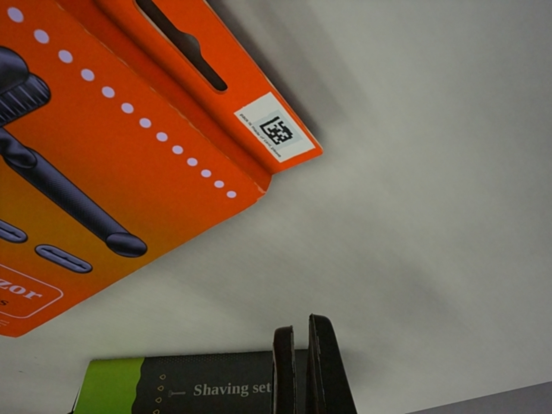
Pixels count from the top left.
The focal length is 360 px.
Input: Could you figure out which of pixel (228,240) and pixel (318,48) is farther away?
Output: Pixel (228,240), it's more distant.
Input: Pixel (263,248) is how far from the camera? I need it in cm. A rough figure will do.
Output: 18 cm from the camera.
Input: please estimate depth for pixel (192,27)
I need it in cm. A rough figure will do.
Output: The camera is 9 cm from pixel (192,27).
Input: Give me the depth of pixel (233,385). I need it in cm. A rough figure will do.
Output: Depth: 26 cm.
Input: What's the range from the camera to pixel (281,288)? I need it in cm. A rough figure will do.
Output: I'd say 21 cm.
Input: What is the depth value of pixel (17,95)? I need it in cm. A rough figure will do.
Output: About 9 cm.
